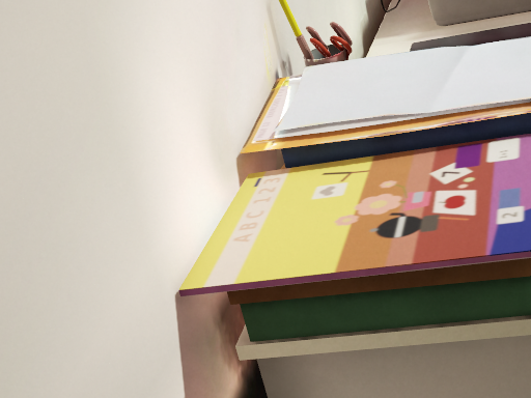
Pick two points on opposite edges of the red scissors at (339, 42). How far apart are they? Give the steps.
Actual size ≈ 3.2 cm
Endpoints: (332, 35), (349, 53)
Size in pixels = √((349 − 332)² + (53 − 35)²) = 25 px
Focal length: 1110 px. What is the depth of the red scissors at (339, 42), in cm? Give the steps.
Depth = focal length × actual size ÷ size in pixels = 1110 × 3.2 ÷ 25 = 142.1 cm
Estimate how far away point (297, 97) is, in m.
1.263
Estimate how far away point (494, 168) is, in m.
1.039
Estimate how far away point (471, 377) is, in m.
1.025
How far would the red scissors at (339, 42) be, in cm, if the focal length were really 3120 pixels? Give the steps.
Depth = focal length × actual size ÷ size in pixels = 3120 × 3.2 ÷ 25 = 399.4 cm
